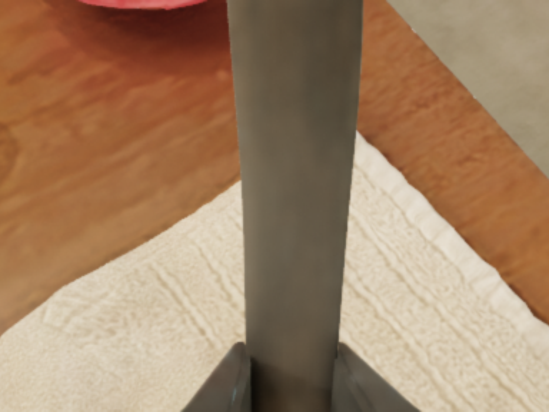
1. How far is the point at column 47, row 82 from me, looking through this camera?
Maybe 35.1 cm.
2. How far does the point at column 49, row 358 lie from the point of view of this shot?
Roughly 27.3 cm from the viewpoint.
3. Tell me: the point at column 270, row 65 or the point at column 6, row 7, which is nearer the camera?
Closer: the point at column 270, row 65
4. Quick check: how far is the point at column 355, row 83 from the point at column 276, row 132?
~1.2 cm
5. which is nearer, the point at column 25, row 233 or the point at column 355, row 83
The point at column 355, row 83, it seems.
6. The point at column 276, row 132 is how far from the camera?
Maybe 9.0 cm.
